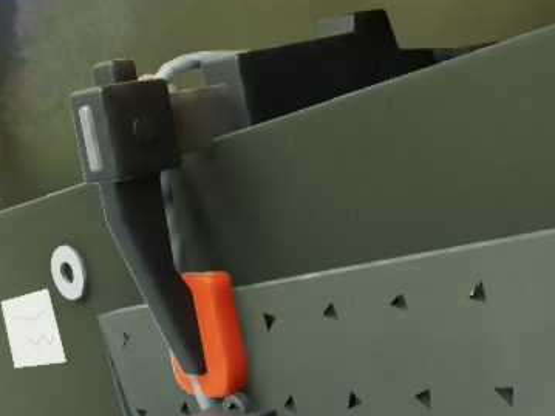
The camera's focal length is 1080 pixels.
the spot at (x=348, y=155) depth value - 0.293 m
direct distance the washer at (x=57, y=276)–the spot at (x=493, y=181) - 0.200 m
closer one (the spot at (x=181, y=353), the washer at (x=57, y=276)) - the spot at (x=181, y=353)
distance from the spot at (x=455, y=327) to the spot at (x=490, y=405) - 0.021 m
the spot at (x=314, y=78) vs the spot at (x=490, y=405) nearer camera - the spot at (x=490, y=405)
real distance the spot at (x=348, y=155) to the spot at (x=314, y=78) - 0.070 m
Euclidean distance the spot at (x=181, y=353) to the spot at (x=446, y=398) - 0.087 m
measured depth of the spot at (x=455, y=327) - 0.266 m
